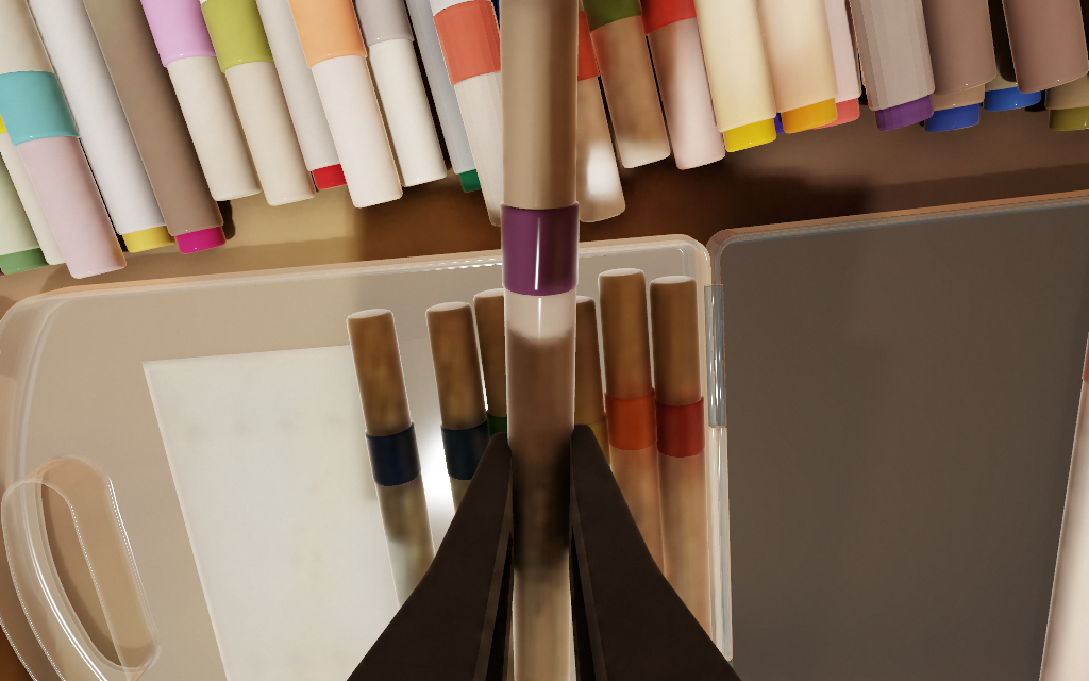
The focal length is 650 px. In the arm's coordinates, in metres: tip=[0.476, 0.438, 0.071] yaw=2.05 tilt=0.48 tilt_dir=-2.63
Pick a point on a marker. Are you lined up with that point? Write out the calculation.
Marker: pixel (86, 243)
Where the gripper would land: (544, 379)
Error right in the picture ≈ -0.089 m
Error up in the picture ≈ 0.033 m
Picture right, in the arm's axes = (cos(yaw), sin(yaw)) = (cos(2.05), sin(2.05)) = (-0.461, 0.887)
Picture up, in the arm's axes = (-sin(yaw), cos(yaw)) = (-0.887, -0.461)
Move = error right · picture right + error up · picture up = -0.089 · (-0.461, 0.887) + 0.033 · (-0.887, -0.461) = (0.012, -0.094) m
New position = tip + move = (0.476, 0.438) + (0.012, -0.094) = (0.488, 0.344) m
Length of the move = √(0.012² + (-0.094)²) = 0.095 m
Lined up (within 0.02 m)? 0.095 ≥ 0.02, so no
